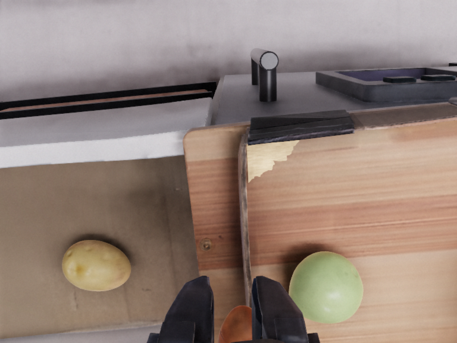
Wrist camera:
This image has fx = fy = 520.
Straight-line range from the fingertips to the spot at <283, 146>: 8.4 centimetres.
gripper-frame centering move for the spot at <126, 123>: 6.4 centimetres to the left and 5.5 centimetres up.
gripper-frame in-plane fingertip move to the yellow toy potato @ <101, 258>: 8.7 centimetres to the left and 3.8 centimetres down.
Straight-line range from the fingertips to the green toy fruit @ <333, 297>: 5.4 centimetres.
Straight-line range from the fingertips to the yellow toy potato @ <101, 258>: 16.0 centimetres.
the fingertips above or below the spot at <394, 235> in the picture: Below.
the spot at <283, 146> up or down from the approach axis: Up.
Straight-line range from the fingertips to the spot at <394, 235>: 10.4 centimetres.
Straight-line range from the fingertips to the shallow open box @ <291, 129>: 8.3 centimetres.
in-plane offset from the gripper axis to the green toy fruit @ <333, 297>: 4.7 centimetres to the right and 1.1 centimetres down.
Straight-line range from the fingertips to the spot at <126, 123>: 14.8 centimetres.
